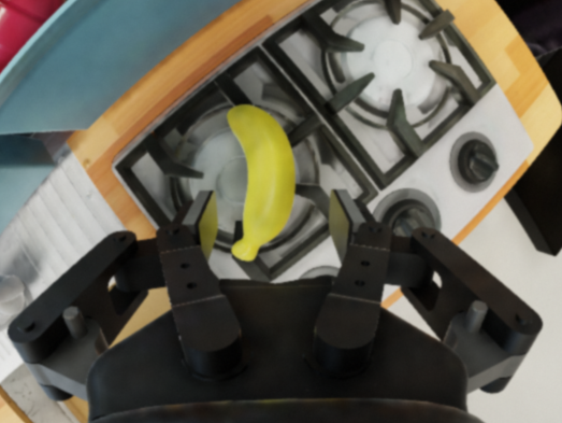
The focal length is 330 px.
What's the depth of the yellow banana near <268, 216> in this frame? Its depth is about 18.5 centimeters.
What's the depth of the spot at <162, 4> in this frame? Its depth is about 12.7 centimeters.
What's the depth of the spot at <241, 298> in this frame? Its depth is about 8.2 centimeters.
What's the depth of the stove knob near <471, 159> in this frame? Its depth is about 22.0 centimeters.
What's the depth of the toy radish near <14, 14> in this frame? Its depth is about 7.8 centimeters.
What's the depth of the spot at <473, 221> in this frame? Its depth is about 25.5 centimeters.
